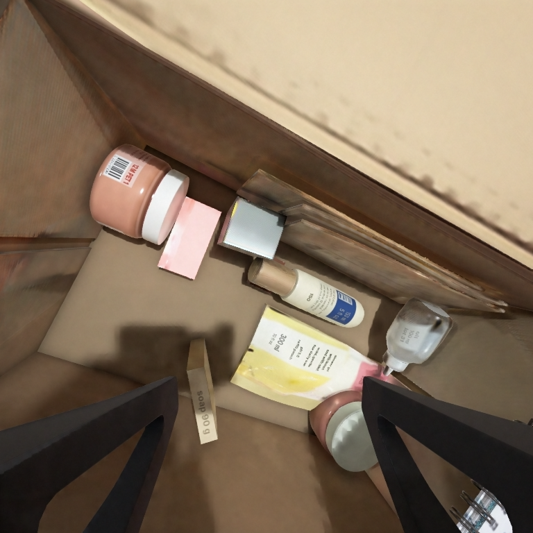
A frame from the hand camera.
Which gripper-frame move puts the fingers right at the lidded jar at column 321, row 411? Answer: Right: 7.6 cm, down: 19.5 cm and forward: 24.2 cm.
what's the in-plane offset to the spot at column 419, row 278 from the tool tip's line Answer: Right: 15.2 cm and up: 1.0 cm.
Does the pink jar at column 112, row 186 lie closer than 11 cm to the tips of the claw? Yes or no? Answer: No.
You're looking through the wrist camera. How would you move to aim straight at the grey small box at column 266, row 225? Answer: Left: 0.1 cm and up: 6.3 cm.
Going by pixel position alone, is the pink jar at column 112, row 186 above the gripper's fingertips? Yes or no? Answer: Yes.
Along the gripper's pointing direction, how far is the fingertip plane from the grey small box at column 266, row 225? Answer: 16.9 cm.
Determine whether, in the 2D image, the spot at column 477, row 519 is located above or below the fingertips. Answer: Below.
